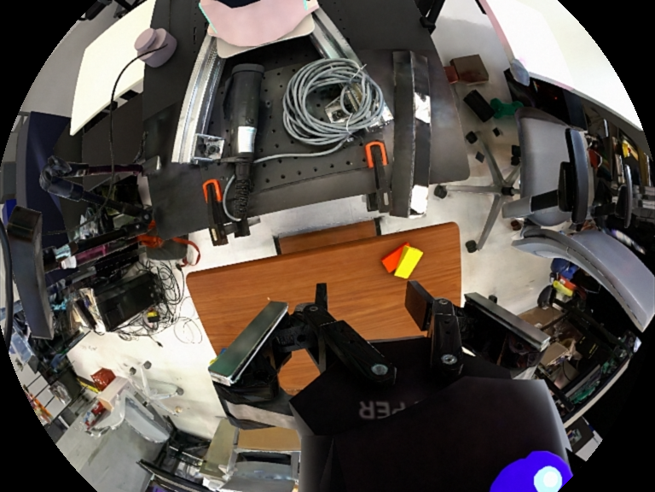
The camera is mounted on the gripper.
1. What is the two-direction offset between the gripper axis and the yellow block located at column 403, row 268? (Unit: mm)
right by 113, then down by 61
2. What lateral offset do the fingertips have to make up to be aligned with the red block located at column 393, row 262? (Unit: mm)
right by 95
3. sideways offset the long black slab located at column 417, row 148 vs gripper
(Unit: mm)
right by 114
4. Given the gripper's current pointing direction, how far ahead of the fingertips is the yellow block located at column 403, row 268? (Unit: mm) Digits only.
230
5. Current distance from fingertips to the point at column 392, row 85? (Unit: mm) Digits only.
345
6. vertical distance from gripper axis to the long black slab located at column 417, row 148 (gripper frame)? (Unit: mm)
up by 148
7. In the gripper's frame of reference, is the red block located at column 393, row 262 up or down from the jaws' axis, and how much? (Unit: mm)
down by 52
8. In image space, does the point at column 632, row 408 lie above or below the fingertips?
below
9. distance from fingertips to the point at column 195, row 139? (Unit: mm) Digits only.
325
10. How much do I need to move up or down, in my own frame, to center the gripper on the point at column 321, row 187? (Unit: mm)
up by 80
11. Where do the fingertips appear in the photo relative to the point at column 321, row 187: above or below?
below
